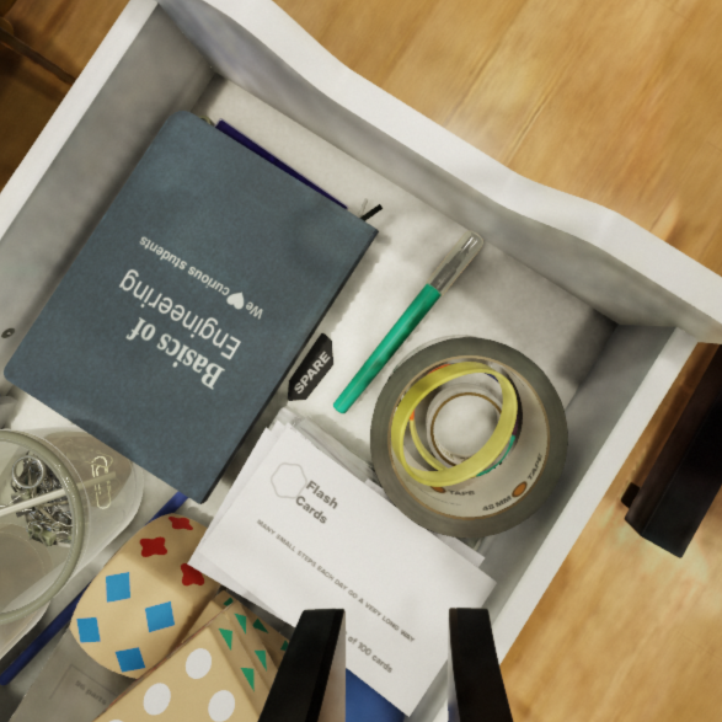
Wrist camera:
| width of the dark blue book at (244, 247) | 0.133 m |
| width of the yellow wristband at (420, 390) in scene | 0.069 m |
